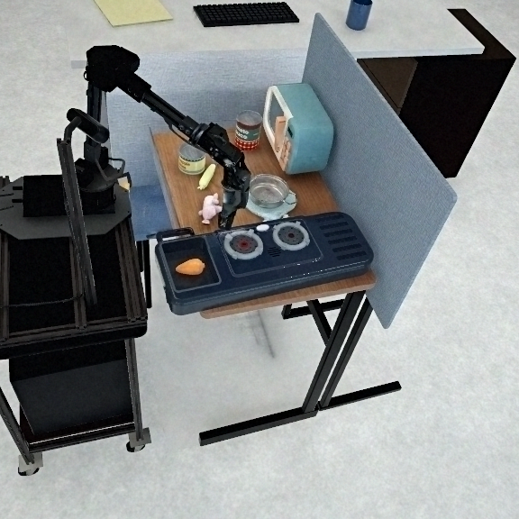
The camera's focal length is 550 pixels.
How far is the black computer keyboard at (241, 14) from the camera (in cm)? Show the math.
Actual span ~ 35.7 cm
Edge pixels: (197, 16), (294, 12)
Apparent span = sqrt((294 - 197)**2 + (16 - 12)**2) = 97 px
Distance = focal length * actual span / apparent span = 550 * 35.7 / 97 = 202.4 cm
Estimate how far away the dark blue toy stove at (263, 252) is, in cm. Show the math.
Actual span ~ 46.5 cm
Edge pixels: (159, 276), (361, 231)
Apparent span = sqrt((361 - 159)**2 + (276 - 231)**2) = 207 px
Distance = focal length * actual span / apparent span = 550 * 46.5 / 207 = 123.6 cm
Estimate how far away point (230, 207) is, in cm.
112.3
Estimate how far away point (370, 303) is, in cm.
134.7
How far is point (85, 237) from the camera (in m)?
1.005
